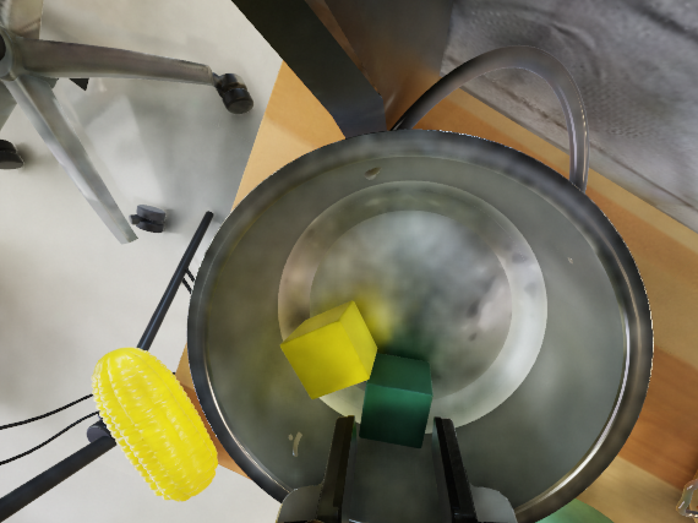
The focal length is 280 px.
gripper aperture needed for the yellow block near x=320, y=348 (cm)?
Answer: 3.8
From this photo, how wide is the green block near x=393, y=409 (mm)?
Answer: 29
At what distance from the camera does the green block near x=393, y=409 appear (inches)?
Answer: 4.9
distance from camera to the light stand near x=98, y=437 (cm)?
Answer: 40.3
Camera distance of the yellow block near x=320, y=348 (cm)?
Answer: 11.8
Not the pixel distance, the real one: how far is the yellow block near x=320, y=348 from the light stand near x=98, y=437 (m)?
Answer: 0.511
